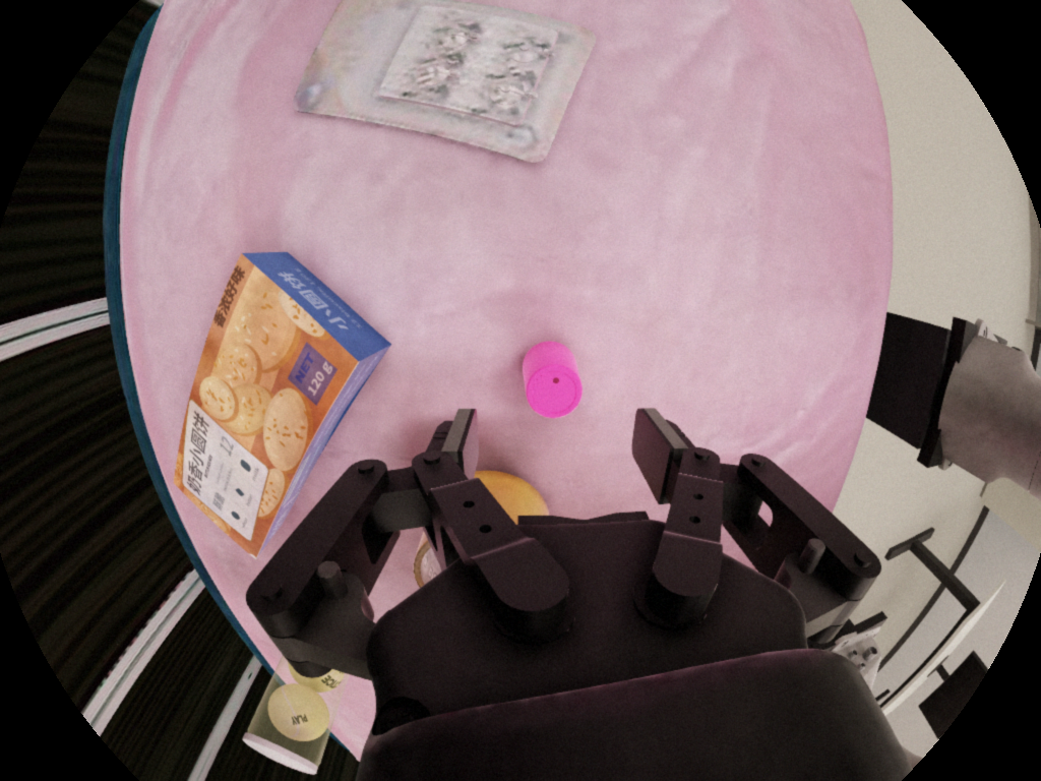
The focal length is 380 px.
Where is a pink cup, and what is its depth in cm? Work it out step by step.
Pixel: (556, 395)
Edge pixels: (524, 383), (579, 375)
Span in pixels = sqrt((579 - 524)^2 + (383 - 375)^2) = 56 px
Real span ≈ 2.6 cm
Depth = focal length * real span / span in pixels = 380 * 2.6 / 56 = 17.6 cm
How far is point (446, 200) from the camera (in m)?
0.191
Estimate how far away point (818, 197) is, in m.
0.181
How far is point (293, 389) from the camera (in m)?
0.176
